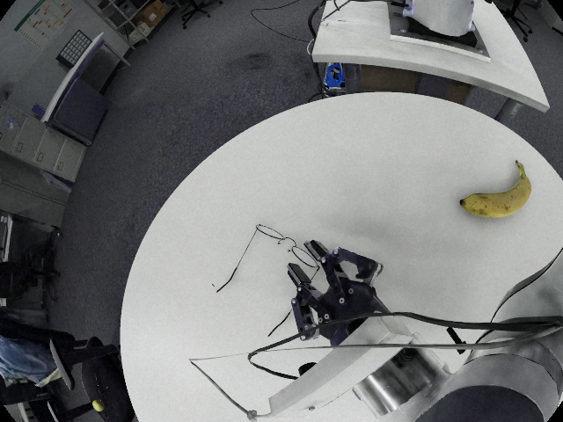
How much distance separates the camera from the black wire framed glasses at (304, 258)? (Unit: centimeters) Roughly is fine.
Around 33 centimeters
the depth at the banana at (477, 202)? (Unit: centimeters) Roughly is fine.
Around 27 centimeters
closer one? the spot at (486, 345) / the spot at (332, 343)
The spot at (486, 345)
Give me the direct distance from the banana at (477, 202) to the black office chair at (114, 411). (Unit: centimeters) Roughly is fine.
Around 149 centimeters
Could you check if the spot at (484, 326) is closer to the camera than 6 centimeters? Return a boolean.
False
